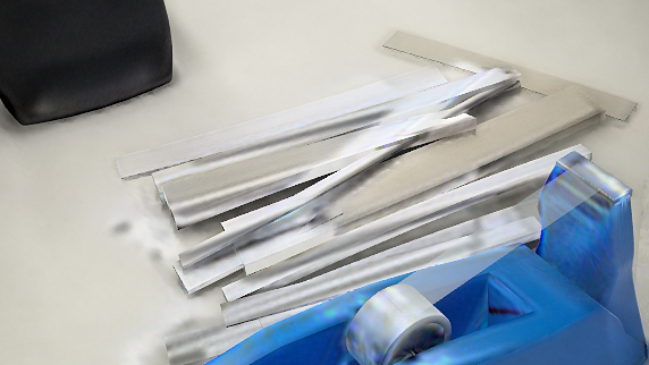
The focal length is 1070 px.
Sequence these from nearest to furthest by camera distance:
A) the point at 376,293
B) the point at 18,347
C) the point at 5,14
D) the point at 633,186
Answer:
1. the point at 376,293
2. the point at 18,347
3. the point at 633,186
4. the point at 5,14

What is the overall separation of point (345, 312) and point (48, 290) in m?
0.217

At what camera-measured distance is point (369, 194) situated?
0.601 m

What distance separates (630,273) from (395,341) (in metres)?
0.125

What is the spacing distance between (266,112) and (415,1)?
6.07 inches

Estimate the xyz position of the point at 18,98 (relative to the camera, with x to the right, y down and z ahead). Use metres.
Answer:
(-0.192, -0.053, 0.676)

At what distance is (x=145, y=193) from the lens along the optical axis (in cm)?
63.6

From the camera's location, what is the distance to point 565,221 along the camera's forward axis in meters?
0.476

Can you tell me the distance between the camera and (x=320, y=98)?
2.256 feet

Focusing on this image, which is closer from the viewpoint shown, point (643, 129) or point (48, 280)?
point (48, 280)

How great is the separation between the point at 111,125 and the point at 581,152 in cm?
29.6

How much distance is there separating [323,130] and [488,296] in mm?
191

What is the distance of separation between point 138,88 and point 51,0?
8.3 cm

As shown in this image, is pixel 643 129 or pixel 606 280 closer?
pixel 606 280

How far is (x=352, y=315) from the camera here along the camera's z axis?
1.429ft

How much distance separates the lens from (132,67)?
0.693 m

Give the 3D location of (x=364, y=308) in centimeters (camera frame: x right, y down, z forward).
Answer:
(1.6, 5.1, 43.0)

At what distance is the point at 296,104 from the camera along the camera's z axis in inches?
26.97

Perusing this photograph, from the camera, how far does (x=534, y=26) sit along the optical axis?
723mm

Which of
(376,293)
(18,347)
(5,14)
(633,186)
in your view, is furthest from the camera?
(5,14)

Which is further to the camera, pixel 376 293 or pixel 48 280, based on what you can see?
pixel 48 280

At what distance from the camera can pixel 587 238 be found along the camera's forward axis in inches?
18.43

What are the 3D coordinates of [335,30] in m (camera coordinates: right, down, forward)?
(0.008, -0.106, 0.743)
